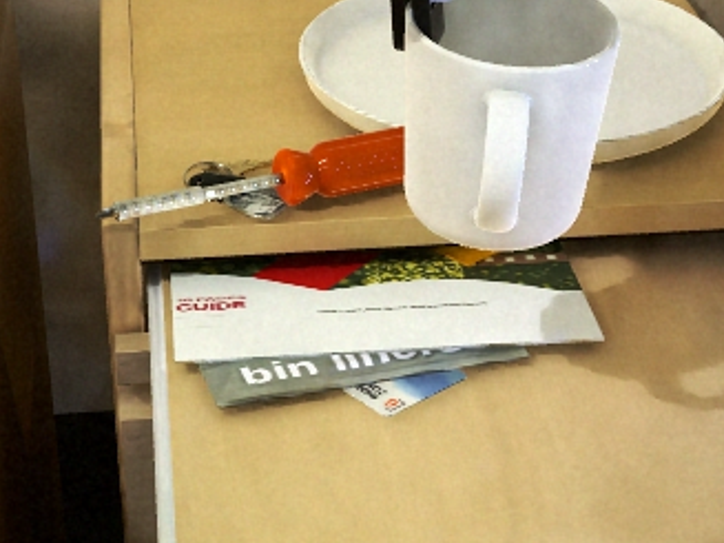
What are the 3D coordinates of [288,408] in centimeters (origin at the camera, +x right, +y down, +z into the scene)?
(-3.5, 6.5, 85.2)

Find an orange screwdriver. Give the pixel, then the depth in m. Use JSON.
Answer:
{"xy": [300, 176], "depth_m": 0.936}

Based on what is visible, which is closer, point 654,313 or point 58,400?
point 654,313

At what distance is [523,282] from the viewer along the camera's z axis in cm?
94.5

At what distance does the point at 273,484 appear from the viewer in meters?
0.801

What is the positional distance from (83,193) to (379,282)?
2.741ft

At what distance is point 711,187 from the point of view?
0.979 m

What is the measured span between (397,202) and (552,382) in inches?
5.72

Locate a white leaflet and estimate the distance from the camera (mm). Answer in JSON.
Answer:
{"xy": [346, 320], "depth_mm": 907}

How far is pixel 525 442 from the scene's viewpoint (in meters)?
0.830

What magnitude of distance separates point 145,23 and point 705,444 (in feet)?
1.690

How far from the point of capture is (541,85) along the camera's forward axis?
2.399 feet

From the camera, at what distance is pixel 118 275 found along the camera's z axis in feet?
3.092

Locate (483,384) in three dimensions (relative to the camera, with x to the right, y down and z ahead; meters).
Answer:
(0.059, 0.055, 0.872)

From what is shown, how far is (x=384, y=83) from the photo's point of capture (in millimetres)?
1077

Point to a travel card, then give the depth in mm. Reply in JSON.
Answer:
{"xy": [392, 391], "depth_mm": 862}

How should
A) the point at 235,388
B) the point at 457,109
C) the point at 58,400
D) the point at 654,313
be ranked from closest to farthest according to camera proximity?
the point at 457,109, the point at 235,388, the point at 654,313, the point at 58,400

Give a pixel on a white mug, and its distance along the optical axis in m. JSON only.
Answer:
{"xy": [510, 138], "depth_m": 0.706}

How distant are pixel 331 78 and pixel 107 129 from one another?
5.61 inches

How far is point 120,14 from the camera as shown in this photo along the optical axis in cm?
117.6

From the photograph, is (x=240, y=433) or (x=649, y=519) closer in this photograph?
(x=649, y=519)
